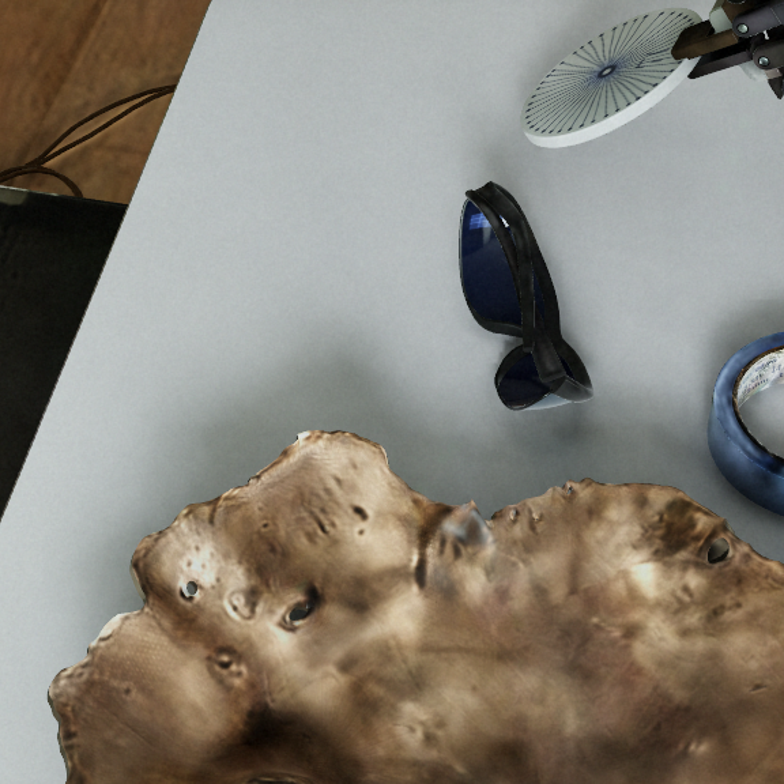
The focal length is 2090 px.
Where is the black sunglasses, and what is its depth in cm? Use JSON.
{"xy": [489, 274], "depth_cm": 100.7}
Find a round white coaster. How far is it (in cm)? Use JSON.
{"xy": [562, 108], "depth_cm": 103.8}
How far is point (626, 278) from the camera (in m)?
1.019
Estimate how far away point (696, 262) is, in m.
1.026
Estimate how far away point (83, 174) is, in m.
2.148
